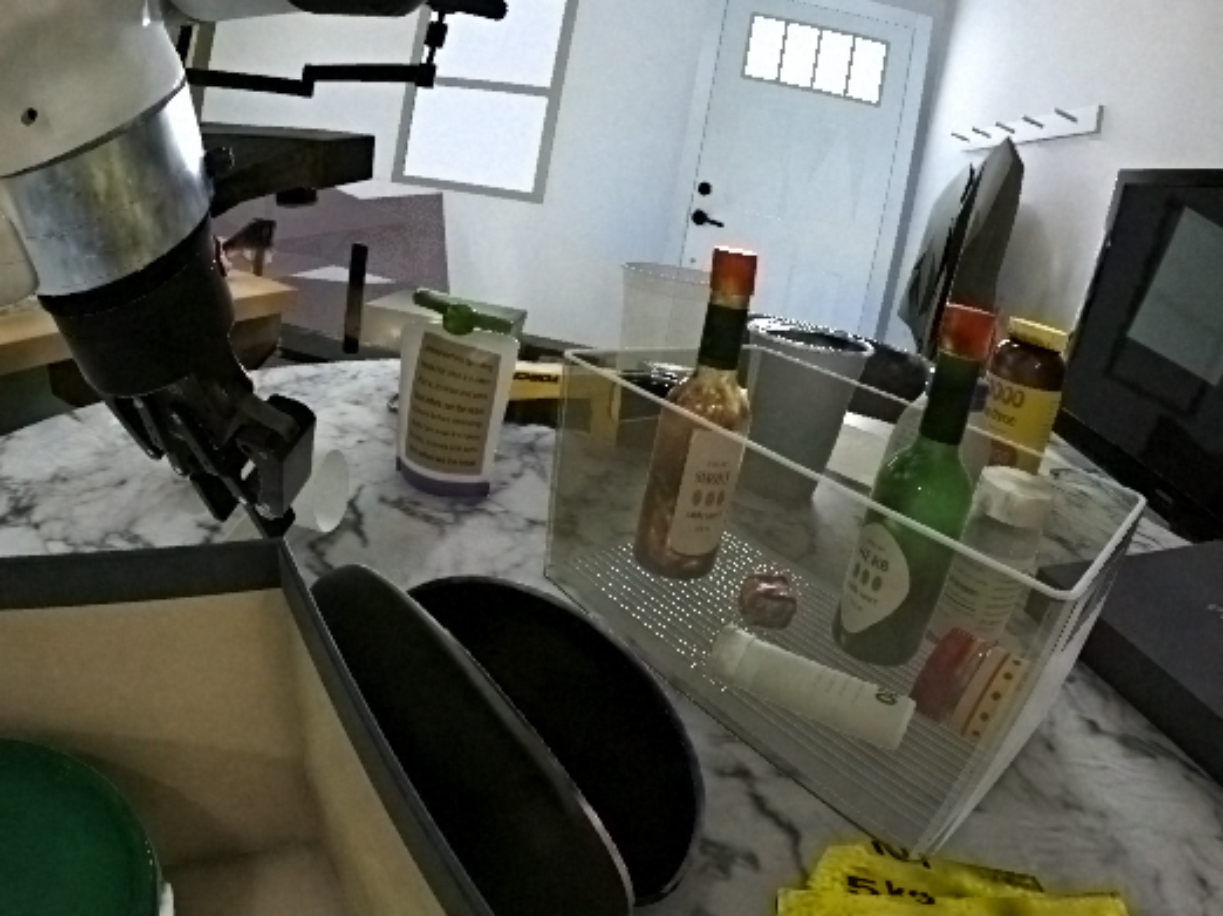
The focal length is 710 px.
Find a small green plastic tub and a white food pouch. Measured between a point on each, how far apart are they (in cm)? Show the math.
Small green plastic tub: pixel (50, 882), depth ≈ 8.3 cm
White food pouch: pixel (448, 385), depth ≈ 43.0 cm
Gap across the image ≈ 9.4 cm
Depth gap = 43.0 − 8.3 = 34.7 cm
Distance = √(gap across the image² + depth gap²) = √(9.4² + 34.7²) = 36.0 cm
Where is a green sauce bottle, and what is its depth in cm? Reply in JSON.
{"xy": [945, 486], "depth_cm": 29.9}
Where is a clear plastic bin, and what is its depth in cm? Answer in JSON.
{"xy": [830, 652], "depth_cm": 23.1}
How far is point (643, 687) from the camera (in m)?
0.23
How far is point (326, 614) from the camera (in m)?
0.20
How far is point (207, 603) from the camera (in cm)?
14.3
